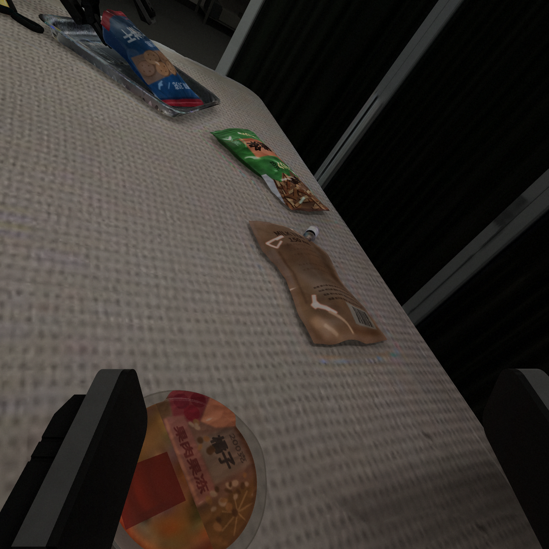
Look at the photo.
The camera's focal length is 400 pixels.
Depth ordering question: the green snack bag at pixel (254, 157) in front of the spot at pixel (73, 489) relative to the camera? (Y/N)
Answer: N
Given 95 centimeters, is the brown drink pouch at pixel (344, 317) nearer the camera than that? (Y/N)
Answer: Y
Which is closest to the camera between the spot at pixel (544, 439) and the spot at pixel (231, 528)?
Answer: spot at pixel (544, 439)
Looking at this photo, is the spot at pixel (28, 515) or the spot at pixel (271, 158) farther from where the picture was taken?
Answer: spot at pixel (271, 158)
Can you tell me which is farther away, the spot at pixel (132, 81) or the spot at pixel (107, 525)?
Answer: spot at pixel (132, 81)
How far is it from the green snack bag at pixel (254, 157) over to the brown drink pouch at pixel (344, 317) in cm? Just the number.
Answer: 30.8
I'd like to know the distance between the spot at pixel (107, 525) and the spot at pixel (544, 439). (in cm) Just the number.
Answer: 8.5
